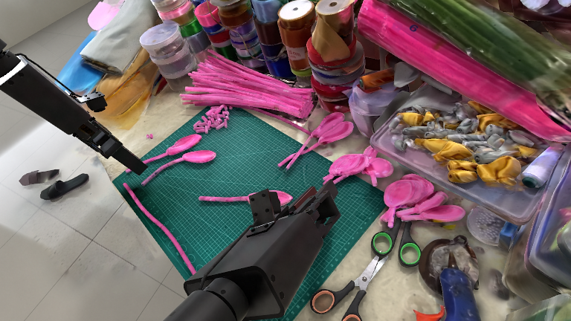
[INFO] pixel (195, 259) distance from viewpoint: 46 cm.
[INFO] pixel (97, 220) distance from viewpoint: 150 cm.
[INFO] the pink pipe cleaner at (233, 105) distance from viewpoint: 65 cm.
